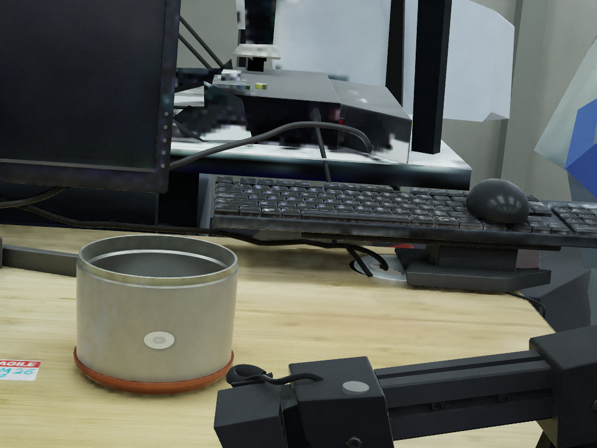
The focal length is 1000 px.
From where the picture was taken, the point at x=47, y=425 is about sixty-three centimetres away.
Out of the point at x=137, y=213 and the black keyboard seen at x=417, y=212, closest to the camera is the black keyboard seen at x=417, y=212.
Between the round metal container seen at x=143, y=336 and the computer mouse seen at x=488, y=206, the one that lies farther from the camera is the computer mouse.
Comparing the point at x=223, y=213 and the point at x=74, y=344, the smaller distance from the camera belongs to the point at x=74, y=344.
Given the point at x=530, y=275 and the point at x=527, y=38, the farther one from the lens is the point at x=527, y=38.
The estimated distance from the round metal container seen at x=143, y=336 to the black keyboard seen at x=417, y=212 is forty centimetres.
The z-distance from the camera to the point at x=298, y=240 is one hundred nine centimetres.
